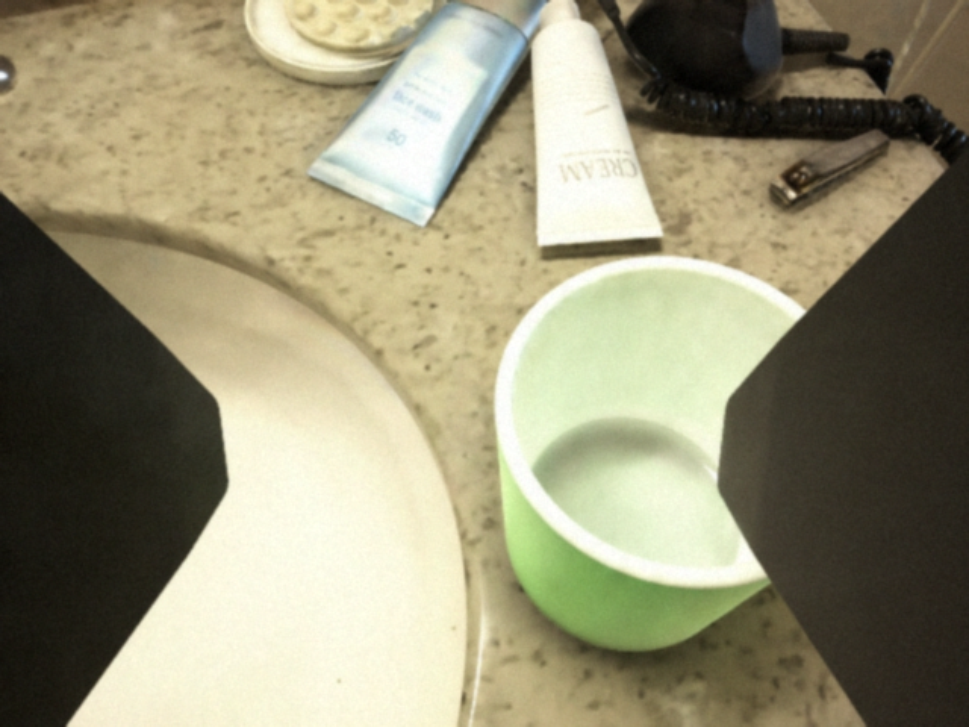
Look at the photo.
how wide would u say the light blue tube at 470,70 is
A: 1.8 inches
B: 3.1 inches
A
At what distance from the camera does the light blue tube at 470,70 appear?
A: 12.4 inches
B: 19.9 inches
A
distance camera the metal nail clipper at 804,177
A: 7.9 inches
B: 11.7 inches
B
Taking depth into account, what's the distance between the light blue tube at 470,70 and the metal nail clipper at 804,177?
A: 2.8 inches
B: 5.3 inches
B
